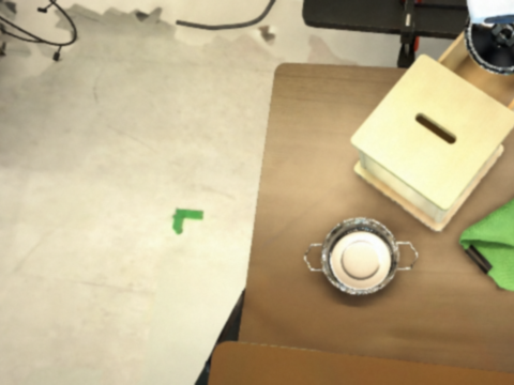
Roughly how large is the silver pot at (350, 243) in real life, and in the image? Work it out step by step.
Real size ≈ 10.1 cm
Opposite edges: (339, 289), (382, 224)
Size in pixels = √((382 - 339)² + (289 - 224)²) = 78 px
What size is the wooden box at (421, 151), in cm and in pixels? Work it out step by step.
Real size ≈ 18.6 cm
Opposite edges: (387, 197), (472, 84)
Size in pixels = √((472 - 387)² + (197 - 84)²) = 141 px
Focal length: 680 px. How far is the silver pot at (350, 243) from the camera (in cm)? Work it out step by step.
Depth = focal length · real size / size in pixels = 680 · 10.1 / 78 = 88.1 cm
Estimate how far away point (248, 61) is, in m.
1.818
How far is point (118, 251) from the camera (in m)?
1.689
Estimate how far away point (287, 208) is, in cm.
93.3
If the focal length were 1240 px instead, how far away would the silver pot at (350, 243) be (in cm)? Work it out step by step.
Depth = focal length · real size / size in pixels = 1240 · 10.1 / 78 = 160.6 cm
